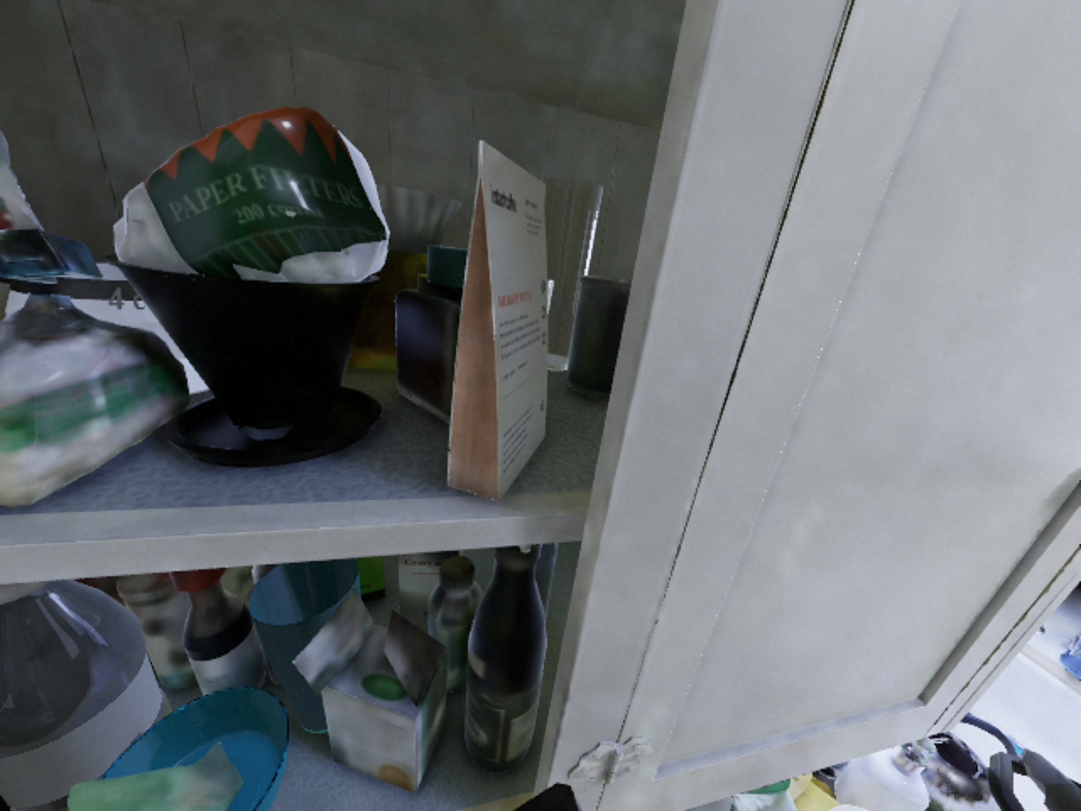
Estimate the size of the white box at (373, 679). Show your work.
Actual size ≈ 14.1 cm
Opposite edges: (340, 763), (399, 615)
Size in pixels = √((399 - 340)² + (763 - 615)²) = 159 px
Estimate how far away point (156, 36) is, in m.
0.310
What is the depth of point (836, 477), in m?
0.215
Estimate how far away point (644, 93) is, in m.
0.337
